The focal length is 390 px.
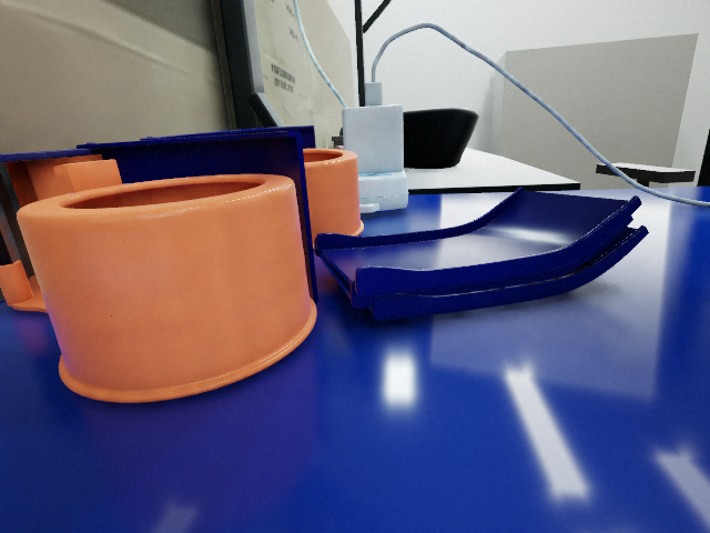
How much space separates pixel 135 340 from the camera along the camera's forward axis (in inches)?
3.70

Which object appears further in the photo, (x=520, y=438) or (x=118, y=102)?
(x=118, y=102)

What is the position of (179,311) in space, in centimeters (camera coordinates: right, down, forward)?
(-4.2, 1.1, 9.4)

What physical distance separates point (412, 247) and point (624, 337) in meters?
0.088

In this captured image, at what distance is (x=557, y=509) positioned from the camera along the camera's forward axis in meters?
0.066

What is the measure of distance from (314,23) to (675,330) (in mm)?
928

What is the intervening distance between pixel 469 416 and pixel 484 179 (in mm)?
477

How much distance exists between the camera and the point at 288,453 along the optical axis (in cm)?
8.0

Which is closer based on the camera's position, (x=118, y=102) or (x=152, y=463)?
(x=152, y=463)

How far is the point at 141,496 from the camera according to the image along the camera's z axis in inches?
2.85

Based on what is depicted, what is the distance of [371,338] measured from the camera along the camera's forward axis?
0.407 ft

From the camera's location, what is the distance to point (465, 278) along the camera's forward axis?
128 millimetres

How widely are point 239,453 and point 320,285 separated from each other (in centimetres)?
9.4

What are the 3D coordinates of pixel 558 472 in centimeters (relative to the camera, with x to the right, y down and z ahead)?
(3.8, 3.8, 7.3)

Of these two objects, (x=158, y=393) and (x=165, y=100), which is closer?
(x=158, y=393)

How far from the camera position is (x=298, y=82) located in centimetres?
71.7

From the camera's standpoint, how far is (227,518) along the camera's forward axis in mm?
67
